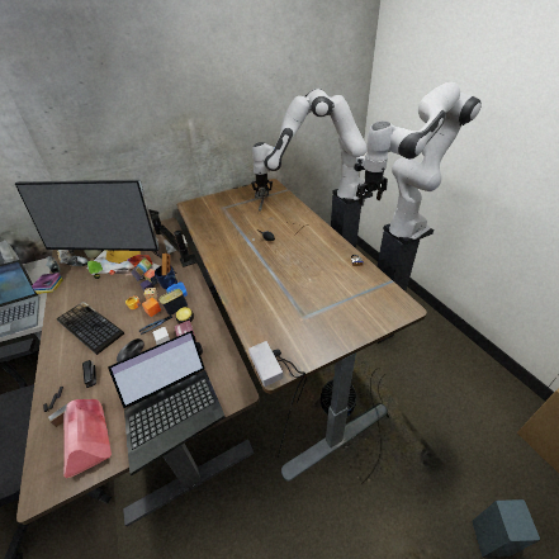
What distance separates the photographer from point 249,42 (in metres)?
1.666

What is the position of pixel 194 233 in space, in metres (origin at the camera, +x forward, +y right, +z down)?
(1.807, -0.488, -0.285)

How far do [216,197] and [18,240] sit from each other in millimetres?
1161

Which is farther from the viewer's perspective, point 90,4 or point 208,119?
point 208,119

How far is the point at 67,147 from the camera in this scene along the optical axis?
5.378 feet

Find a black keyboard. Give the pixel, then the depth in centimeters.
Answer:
(81,327), 144.4 centimeters

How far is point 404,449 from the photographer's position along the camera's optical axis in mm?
1783

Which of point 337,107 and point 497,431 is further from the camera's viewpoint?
point 497,431

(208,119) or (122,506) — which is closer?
(122,506)

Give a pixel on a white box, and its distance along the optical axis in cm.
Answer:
[260,354], 115.9 cm

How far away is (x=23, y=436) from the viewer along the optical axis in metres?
1.445

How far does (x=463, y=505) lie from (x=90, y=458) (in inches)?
63.97

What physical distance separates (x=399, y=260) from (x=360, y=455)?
3.453 feet

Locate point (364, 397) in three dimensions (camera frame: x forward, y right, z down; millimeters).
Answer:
(1992, 514, 681)

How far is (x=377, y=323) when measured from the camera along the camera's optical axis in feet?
4.220

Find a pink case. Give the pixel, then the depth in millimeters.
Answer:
(90,431), 1076 millimeters

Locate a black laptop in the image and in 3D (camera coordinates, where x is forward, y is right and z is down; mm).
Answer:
(184,399), at (1188, -337, 411)

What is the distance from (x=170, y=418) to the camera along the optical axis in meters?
1.143

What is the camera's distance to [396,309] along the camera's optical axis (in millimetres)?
1332

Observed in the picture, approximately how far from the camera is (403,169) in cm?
146.2

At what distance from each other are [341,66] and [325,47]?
0.181m
